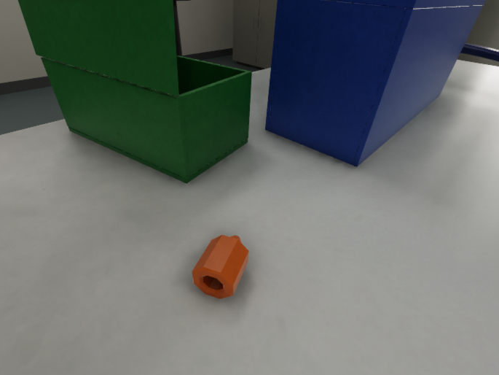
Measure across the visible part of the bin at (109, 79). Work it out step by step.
Actual size ≈ 18.6 cm
Edge pixels: (53, 91), (250, 91)
Apparent size = 250 - 53 = 197 px
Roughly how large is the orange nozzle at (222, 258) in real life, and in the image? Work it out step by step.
Actual size ≈ 3.6 cm
Edge pixels: (207, 294), (233, 235)
Apparent size = sqrt((233 - 207)^2 + (294 - 235)^2) = 64 px
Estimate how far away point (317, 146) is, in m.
0.280
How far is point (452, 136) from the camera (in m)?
0.334
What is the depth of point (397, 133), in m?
0.334
